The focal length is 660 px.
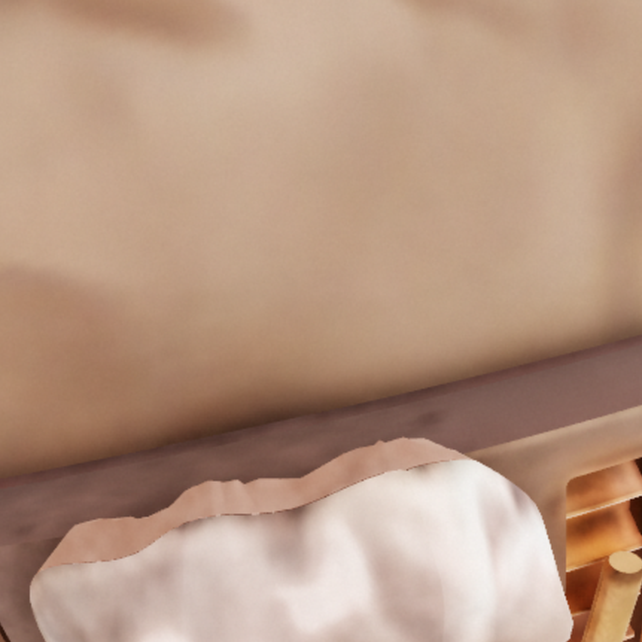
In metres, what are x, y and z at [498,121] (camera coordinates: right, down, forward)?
(0.033, -0.037, 0.115)

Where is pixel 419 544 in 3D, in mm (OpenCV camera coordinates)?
(12, 26, 74)

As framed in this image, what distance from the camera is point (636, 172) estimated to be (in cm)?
12.0

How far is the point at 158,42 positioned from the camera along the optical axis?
4.14 inches

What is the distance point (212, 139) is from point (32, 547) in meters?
0.08

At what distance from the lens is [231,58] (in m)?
0.11

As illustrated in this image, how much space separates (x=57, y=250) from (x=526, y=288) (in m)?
0.09

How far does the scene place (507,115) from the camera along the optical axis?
0.12 metres

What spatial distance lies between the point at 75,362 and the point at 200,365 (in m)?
0.02

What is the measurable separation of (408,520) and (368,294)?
54mm

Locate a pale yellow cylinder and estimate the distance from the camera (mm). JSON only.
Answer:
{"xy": [627, 568], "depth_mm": 114}

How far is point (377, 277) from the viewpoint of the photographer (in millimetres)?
121

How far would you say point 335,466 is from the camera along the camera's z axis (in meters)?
0.09

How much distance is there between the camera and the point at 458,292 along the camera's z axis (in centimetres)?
12.3

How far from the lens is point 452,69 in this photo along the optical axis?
0.11 meters
